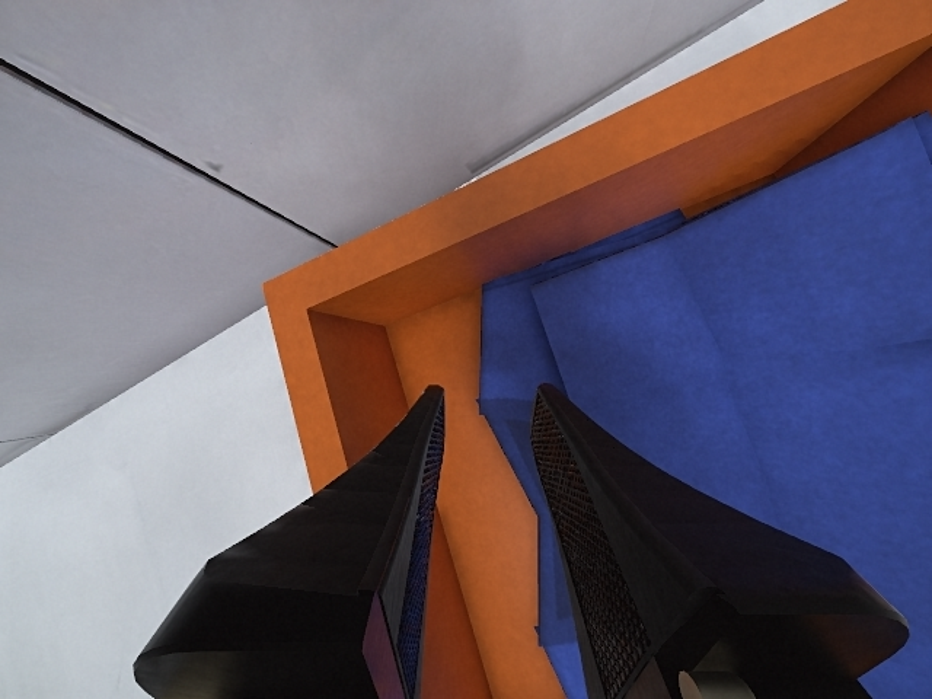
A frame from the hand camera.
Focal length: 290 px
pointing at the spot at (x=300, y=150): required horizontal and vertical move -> Left 8.7 centimetres / up 8.5 centimetres.
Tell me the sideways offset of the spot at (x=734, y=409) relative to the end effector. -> Right 12.7 centimetres.
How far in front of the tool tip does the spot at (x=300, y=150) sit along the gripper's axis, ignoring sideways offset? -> 8.8 centimetres.
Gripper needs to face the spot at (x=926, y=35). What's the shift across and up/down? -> Right 13.2 centimetres / up 10.8 centimetres.
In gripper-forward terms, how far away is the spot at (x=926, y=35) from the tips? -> 4.0 centimetres.
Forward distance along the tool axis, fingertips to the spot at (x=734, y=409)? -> 3.6 centimetres.
